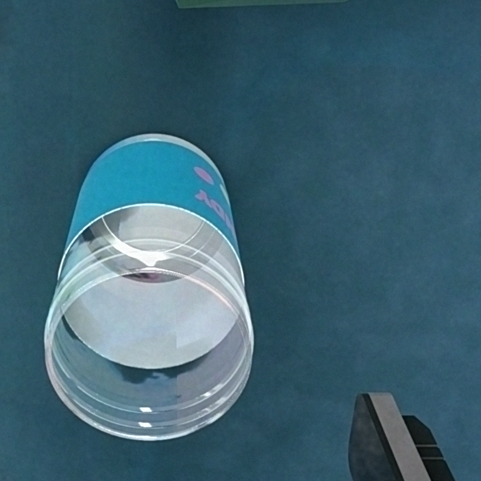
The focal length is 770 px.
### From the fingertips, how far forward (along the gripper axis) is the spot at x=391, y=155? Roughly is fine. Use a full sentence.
The spot at x=391, y=155 lies ahead of the gripper tips, along the gripper axis, by 12 centimeters.

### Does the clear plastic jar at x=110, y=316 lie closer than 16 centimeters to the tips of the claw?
yes

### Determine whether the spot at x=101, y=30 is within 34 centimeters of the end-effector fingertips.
yes

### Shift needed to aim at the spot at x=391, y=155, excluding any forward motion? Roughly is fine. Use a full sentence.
In its own frame, the gripper should go toward the spot at x=391, y=155 by 8 centimeters right and 2 centimeters up.

